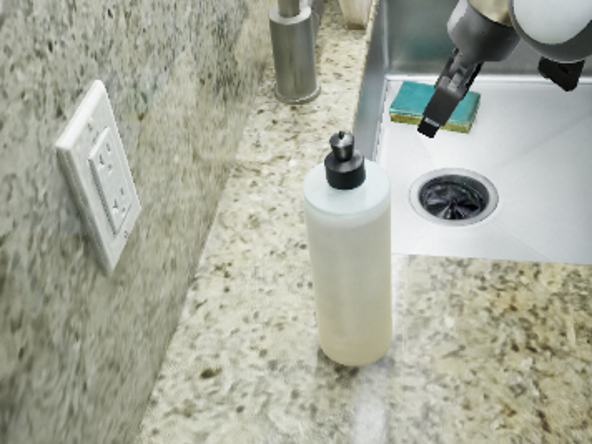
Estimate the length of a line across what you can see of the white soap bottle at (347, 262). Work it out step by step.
Real size ≈ 5.8 cm
Edges: (310, 263), (390, 262)
Size in pixels = sqrt((390 - 310)^2 + (263 - 262)^2) = 80 px
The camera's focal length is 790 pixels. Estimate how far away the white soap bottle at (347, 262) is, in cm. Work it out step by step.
Depth = focal length * real size / size in pixels = 790 * 5.8 / 80 = 57.3 cm
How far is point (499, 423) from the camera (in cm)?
59.3
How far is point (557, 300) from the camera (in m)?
0.67
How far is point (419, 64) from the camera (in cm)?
119.5
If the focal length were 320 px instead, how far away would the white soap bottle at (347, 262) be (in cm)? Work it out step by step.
Depth = focal length * real size / size in pixels = 320 * 5.8 / 80 = 23.2 cm
